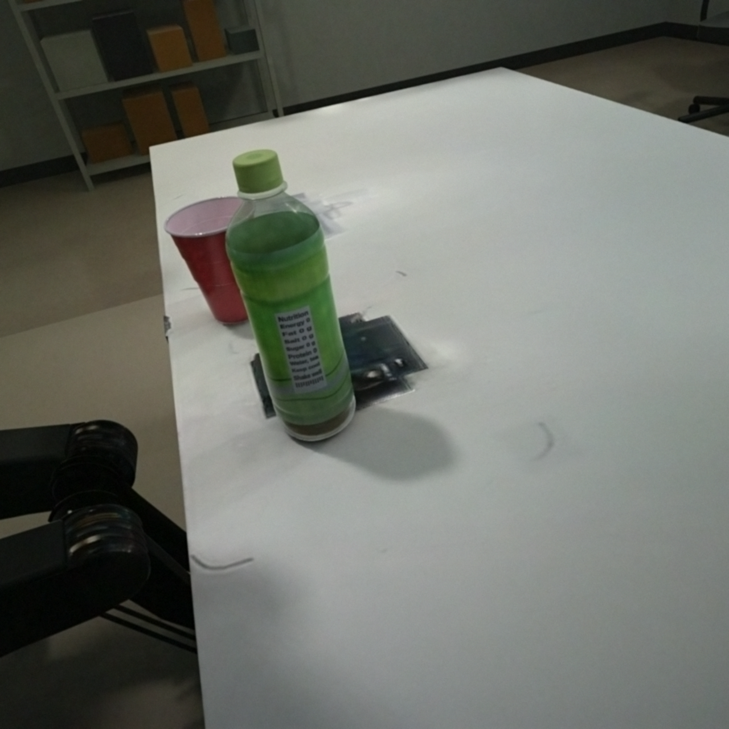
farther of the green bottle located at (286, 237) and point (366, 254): Point (366, 254).
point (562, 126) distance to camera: 100.1 centimeters.
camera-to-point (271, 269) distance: 37.7 centimeters.
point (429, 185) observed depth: 87.4 centimeters.
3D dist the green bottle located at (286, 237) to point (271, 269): 2.2 centimeters.
